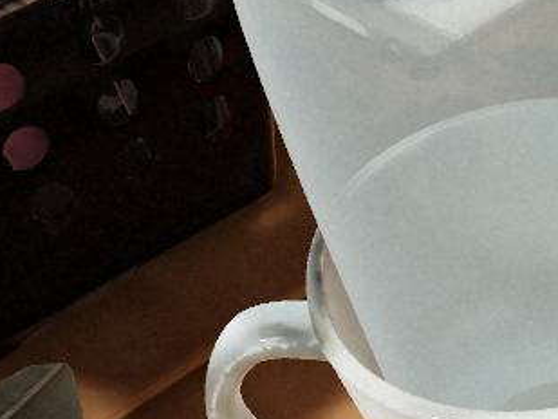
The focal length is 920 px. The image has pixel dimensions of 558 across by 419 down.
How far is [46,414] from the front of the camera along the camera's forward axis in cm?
9.9

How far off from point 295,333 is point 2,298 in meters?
0.164

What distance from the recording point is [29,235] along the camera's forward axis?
0.971 feet

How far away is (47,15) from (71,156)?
49mm

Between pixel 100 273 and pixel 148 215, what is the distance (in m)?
0.026

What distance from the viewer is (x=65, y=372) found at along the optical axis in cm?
10.6

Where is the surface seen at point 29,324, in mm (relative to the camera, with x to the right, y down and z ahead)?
(-84, 39, 317)

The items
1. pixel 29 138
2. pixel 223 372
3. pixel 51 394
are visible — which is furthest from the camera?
pixel 29 138

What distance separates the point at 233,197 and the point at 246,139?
2.4 centimetres

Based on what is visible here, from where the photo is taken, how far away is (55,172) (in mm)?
287

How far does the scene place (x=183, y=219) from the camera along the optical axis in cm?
32.6

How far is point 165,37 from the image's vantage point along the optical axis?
28.1cm

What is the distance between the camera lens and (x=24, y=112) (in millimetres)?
272

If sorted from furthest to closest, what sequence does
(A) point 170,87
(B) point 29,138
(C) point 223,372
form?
(B) point 29,138 → (A) point 170,87 → (C) point 223,372

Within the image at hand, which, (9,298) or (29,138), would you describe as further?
(29,138)

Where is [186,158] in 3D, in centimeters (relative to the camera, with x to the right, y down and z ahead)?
(-3.1, -1.7, 31.1)

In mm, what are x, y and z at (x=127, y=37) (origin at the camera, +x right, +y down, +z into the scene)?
(-44, -51, 275)

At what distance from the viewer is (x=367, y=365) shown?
0.176 metres

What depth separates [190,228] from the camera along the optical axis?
1.084 ft

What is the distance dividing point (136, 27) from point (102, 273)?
90mm

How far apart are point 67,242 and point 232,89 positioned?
73 mm
